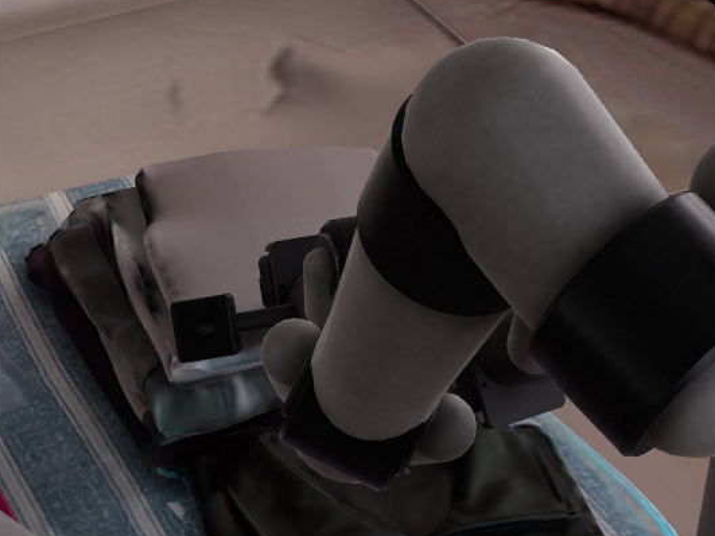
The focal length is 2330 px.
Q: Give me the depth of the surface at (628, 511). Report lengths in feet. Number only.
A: 5.7
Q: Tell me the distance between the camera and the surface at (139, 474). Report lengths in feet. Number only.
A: 5.8
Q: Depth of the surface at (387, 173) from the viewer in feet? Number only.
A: 3.2
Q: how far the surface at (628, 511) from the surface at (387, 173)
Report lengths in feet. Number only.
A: 2.7
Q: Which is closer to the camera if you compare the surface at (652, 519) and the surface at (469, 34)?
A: surface at (652, 519)
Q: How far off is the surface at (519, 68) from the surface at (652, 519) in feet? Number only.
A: 2.8
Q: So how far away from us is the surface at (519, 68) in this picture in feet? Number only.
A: 3.1
